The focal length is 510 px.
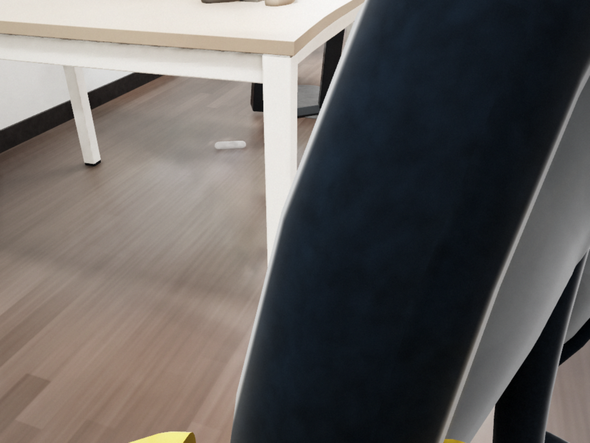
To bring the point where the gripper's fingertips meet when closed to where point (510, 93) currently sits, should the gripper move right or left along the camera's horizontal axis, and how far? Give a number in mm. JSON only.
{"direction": "right", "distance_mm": 19}

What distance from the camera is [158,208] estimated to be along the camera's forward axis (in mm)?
1835

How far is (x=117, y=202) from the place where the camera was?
1871 millimetres

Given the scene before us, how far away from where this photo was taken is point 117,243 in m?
1.643

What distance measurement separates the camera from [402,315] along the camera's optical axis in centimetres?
5.0

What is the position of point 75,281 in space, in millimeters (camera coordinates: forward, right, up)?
(1473, -632, -172)

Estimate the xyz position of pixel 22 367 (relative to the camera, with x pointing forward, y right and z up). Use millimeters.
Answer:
(1195, -636, -341)

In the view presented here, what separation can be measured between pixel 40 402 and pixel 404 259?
1.265 m

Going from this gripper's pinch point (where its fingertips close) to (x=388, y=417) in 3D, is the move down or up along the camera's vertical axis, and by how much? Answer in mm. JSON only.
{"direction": "up", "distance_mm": 21}

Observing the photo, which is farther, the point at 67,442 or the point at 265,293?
the point at 67,442

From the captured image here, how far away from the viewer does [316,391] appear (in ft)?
0.178

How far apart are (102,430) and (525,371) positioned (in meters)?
0.940

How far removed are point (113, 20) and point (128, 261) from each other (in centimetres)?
79.8

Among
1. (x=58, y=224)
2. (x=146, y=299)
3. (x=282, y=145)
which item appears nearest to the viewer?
(x=282, y=145)

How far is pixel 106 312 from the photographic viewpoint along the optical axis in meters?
1.362

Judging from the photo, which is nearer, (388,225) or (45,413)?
(388,225)

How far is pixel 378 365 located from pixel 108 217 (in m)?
1.845

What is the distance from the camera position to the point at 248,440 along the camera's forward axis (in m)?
0.061

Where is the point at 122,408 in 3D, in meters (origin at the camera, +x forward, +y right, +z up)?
(1.101, -0.372, -0.403)

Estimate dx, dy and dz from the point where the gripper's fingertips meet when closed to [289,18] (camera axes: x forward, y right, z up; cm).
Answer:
(88.2, -1.2, 42.6)

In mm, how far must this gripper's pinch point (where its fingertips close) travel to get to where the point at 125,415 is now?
1124

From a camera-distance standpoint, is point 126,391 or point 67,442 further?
point 126,391

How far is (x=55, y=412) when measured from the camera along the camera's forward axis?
109.0cm

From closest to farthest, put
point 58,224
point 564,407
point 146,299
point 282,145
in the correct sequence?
point 282,145 < point 564,407 < point 146,299 < point 58,224

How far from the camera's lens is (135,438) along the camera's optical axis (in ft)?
3.410

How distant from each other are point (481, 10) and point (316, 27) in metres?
0.954

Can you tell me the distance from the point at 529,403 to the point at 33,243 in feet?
5.269
